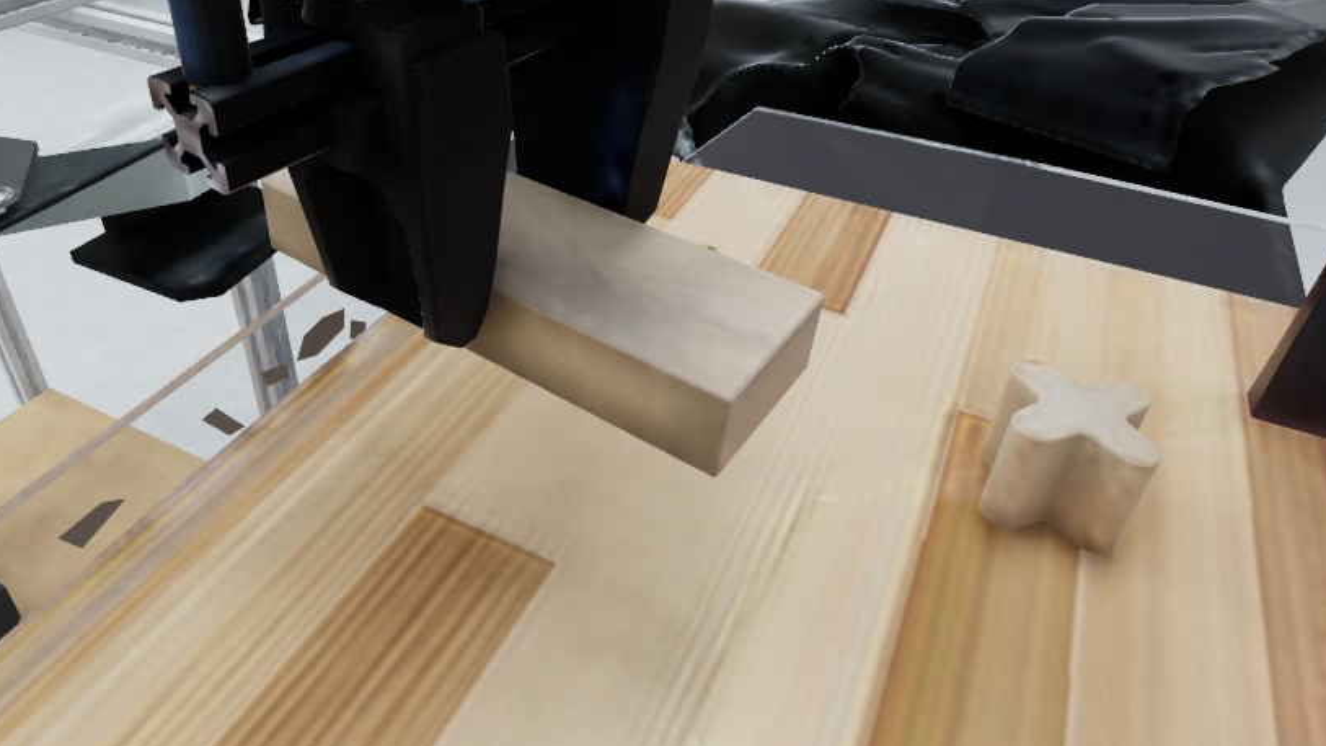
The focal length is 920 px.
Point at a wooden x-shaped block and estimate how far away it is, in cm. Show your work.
Location: (1049, 451)
Endpoints: (986, 433), (1151, 478)
Size in the image = √((1151 - 986)² + (478 - 433)²) = 171 px
Physical size ≈ 3.4 cm
Depth = focal length × physical size / size in the image = 920 × 3.4 / 171 = 18.3 cm
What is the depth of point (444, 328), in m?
0.124
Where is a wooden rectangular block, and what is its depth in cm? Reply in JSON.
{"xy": [705, 317], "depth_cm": 12.6}
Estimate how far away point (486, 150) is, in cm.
11.1
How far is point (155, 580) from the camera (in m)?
0.173
